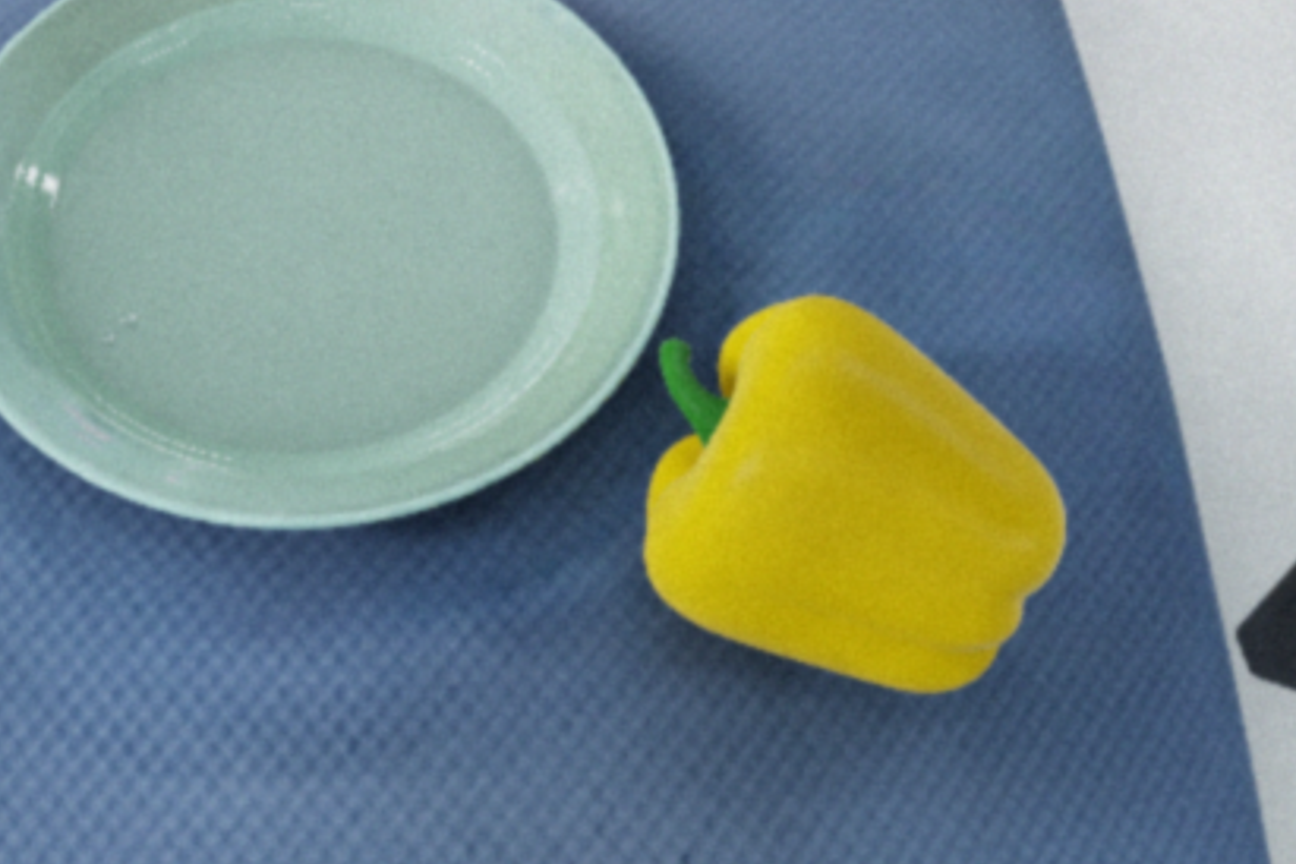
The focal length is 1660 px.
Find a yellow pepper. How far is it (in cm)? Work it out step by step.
Pixel: (811, 540)
Edges: (797, 660), (895, 334)
Size in the image = sqrt((895 - 797)**2 + (660 - 334)**2) = 340 px
True size ~ 7.7 cm
Depth = focal length * true size / size in the image = 1660 * 7.7 / 340 = 37.6 cm
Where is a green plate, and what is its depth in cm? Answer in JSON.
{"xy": [263, 260], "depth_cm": 42.3}
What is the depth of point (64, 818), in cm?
34.7
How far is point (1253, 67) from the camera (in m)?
0.641
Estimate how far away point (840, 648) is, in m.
0.370
